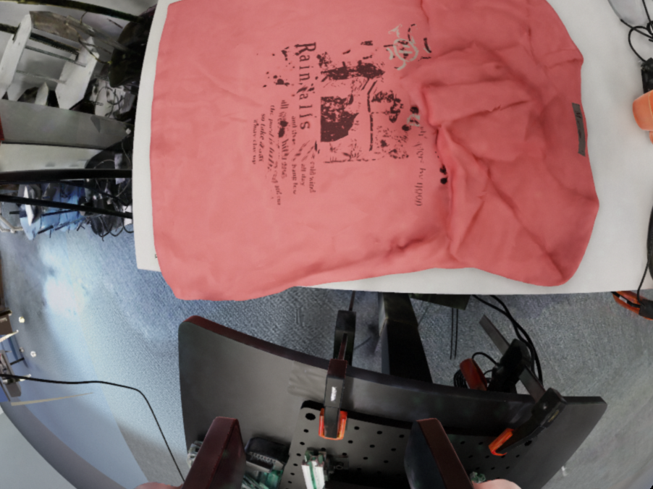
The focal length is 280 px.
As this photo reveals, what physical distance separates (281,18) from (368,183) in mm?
217

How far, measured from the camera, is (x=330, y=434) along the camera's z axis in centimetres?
24.2

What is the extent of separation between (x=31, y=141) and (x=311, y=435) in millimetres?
946

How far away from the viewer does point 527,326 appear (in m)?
0.977

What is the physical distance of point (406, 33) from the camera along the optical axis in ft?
0.767

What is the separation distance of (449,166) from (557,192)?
13.9cm

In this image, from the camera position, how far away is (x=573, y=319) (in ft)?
3.068

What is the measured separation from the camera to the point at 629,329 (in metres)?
0.877

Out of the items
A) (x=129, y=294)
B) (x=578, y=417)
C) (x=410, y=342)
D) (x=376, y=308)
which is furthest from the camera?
(x=129, y=294)

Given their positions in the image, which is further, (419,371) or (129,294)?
(129,294)

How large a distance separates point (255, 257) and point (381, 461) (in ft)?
0.918

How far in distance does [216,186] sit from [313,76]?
0.156 metres

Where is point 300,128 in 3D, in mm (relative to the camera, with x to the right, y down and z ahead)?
(-26, -116, 267)

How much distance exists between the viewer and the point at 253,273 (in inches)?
11.79

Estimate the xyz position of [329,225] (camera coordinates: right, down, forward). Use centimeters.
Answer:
(0.3, -1.9, 27.9)

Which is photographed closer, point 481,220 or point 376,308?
point 481,220

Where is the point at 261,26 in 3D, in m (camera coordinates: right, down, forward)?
(-0.073, -0.249, 0.251)

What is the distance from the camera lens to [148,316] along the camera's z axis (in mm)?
1243

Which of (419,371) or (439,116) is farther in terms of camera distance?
(419,371)

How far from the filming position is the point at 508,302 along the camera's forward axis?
3.199 feet

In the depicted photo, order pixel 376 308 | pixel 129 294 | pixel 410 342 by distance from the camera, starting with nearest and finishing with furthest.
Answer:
pixel 410 342 → pixel 376 308 → pixel 129 294

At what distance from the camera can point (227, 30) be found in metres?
0.256

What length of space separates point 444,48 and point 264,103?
20.0cm
